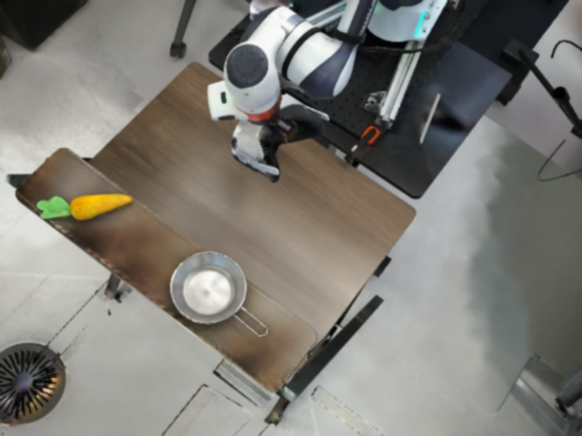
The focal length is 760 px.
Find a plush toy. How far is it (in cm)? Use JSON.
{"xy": [63, 210], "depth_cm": 142.3}
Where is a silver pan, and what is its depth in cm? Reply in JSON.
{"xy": [206, 276], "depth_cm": 141.0}
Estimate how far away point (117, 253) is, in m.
1.42
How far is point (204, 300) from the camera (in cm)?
139.1
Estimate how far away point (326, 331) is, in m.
1.52
